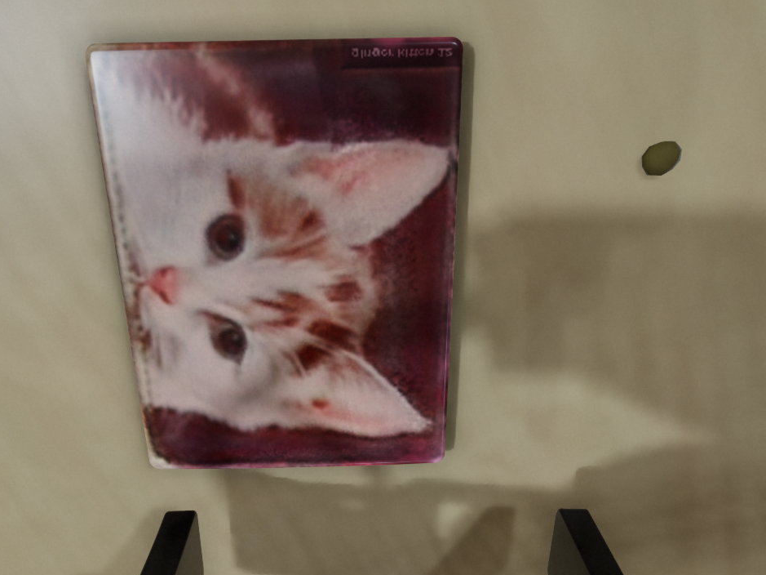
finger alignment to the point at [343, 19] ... Left 0.8 centimeters and up 11.6 centimeters.
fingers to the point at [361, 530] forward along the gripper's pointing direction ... 0.6 centimeters.
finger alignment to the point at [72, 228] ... Left 7.0 centimeters and up 7.3 centimeters.
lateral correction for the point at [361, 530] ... Left 0.3 centimeters.
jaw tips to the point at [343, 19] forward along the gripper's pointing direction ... 0.8 centimeters.
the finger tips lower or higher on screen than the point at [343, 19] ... Lower.
